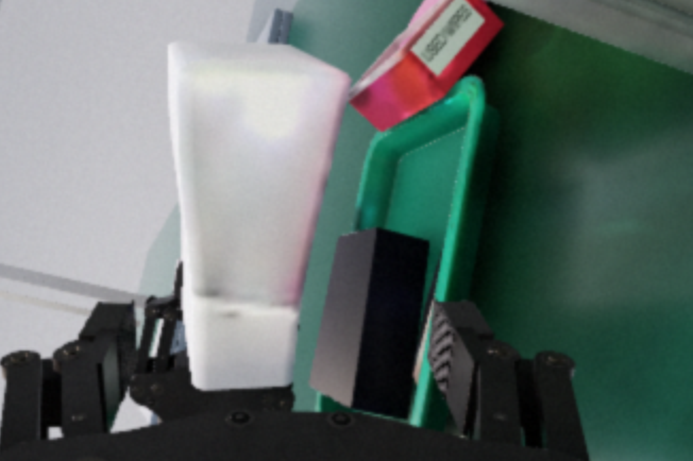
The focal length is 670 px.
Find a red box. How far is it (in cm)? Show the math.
Location: (398, 83)
Edge pixels: (367, 119), (484, 3)
Apparent size = √((484 − 367)² + (119 − 3)²) = 165 px
True size ≈ 13.2 cm
Distance from the camera = focal length × true size ÷ apparent size = 670 × 13.2 ÷ 165 = 53.6 cm
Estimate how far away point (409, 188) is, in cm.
59.4
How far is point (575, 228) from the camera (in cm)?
36.7
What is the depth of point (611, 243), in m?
0.34
